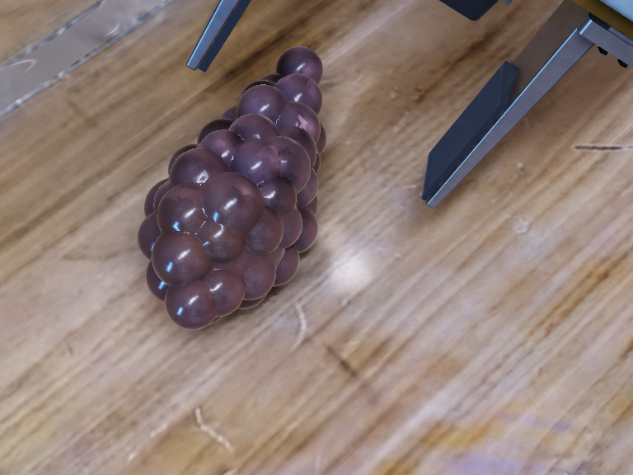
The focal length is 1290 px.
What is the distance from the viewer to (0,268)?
0.52 metres

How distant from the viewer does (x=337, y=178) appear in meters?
0.55

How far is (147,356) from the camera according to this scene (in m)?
0.51

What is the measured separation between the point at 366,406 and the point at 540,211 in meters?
0.12

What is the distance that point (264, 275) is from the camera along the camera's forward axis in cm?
47.8

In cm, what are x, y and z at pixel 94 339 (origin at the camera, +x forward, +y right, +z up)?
(50.9, -8.7, -4.0)

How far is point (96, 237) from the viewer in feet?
1.74

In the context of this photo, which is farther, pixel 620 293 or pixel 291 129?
pixel 620 293

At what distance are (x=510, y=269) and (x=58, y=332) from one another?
18.7cm

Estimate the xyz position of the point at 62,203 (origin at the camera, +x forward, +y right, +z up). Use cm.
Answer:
(53.6, -10.5, 1.4)

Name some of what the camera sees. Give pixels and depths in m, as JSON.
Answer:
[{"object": "purple toy grapes", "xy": [230, 222], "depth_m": 0.463}]

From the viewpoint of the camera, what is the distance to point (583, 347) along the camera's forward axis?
1.726 ft

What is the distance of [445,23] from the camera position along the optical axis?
600 millimetres

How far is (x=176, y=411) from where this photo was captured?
49.8 cm

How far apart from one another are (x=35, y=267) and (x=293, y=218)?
0.11 meters

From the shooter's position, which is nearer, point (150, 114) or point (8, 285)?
point (8, 285)

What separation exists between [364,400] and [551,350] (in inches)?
3.21

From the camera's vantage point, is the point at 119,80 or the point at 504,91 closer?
the point at 504,91
